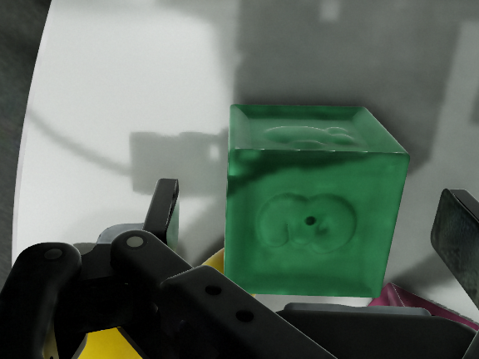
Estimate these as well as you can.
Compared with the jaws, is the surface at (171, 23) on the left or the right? left
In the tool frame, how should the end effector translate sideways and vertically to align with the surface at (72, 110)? 0.090 metres left, 0.019 metres up
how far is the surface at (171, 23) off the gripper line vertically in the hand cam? 0.053 metres up
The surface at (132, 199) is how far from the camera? 0.210 metres
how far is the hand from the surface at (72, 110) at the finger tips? 0.098 metres
